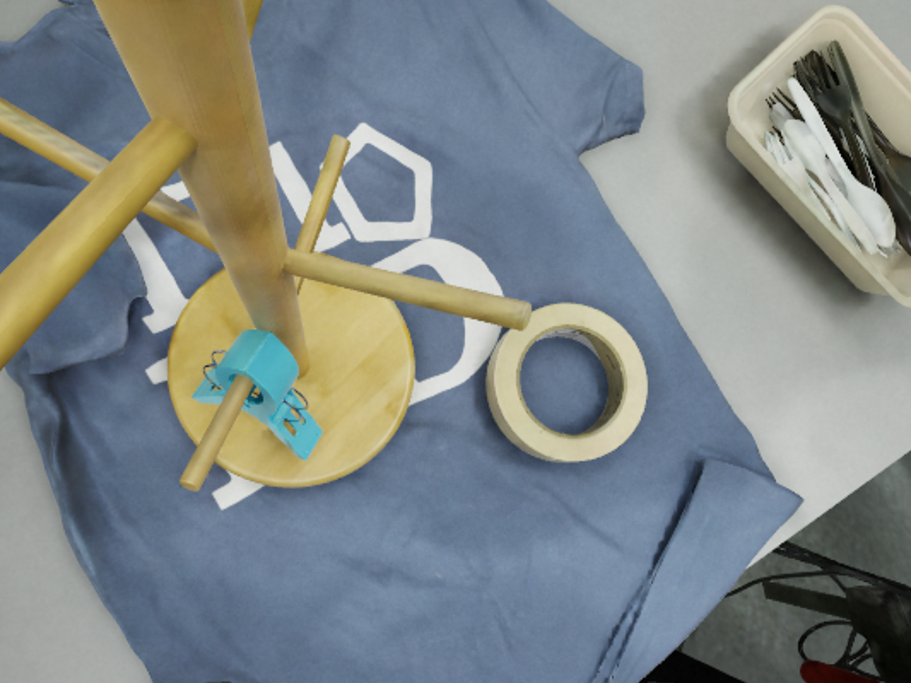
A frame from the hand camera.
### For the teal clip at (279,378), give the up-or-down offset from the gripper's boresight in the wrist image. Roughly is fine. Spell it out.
up two centimetres

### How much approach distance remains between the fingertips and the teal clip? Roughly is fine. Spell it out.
sixteen centimetres

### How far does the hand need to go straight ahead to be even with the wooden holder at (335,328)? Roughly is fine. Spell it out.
thirty centimetres

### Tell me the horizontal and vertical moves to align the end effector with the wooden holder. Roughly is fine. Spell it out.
left seven centimetres; up two centimetres

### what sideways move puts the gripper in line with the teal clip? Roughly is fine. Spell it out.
left seven centimetres

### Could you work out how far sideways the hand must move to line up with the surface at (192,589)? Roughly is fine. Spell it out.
left sixteen centimetres

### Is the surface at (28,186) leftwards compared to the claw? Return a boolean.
true

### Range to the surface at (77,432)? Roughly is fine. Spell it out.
forty centimetres

